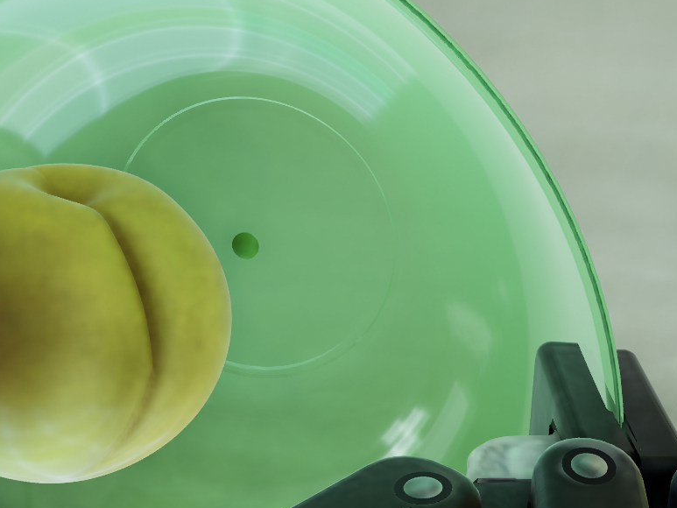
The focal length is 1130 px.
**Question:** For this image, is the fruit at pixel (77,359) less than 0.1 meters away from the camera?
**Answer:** No

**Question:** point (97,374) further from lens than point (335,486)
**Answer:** Yes

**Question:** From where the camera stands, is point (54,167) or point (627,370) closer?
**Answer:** point (627,370)

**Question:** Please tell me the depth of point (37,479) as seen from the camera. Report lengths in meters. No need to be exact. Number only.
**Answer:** 0.20

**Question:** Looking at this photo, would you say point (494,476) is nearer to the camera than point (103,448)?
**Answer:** Yes

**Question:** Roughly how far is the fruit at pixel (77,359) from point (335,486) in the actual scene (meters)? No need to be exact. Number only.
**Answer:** 0.08

